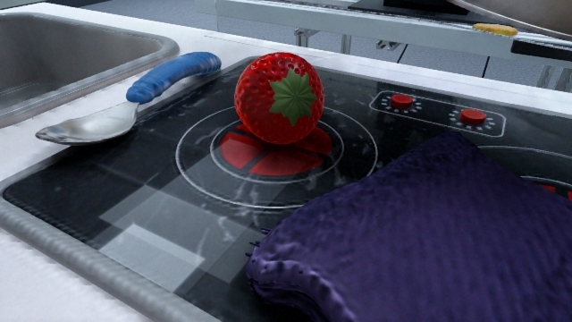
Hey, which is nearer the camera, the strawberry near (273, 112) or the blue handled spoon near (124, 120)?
the strawberry
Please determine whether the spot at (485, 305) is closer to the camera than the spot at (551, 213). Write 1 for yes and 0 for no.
1
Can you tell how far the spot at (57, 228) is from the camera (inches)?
5.0 in
